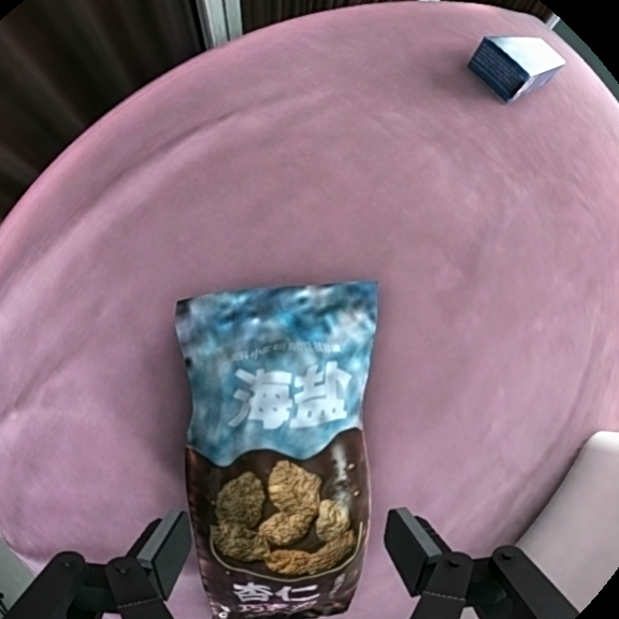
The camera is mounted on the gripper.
(1) How far is the spot at pixel (553, 182) from where the picture was taken? Give it in inches. A rough figure will do.
Solution: 7in
(2) Find the distance between the spot at pixel (315, 508) and the camera. Give it in inches. A rough figure will do.
Solution: 4in
(3) Could you estimate how far the blue cookie box at (487, 76) is from the camera? Give it in inches. A rough figure will do.
Solution: 7in
(4) Give the depth of the spot at pixel (236, 618) relative to the camera. Give it in inches. A rough figure will do.
Solution: 4in
(5) Which one is deeper in the image, the spot at pixel (199, 469) or the spot at pixel (521, 303)?
Solution: The spot at pixel (521, 303)
(6) How far is the spot at pixel (351, 371) from where the picture was taken? Give it in inches. A rough figure will do.
Solution: 4in
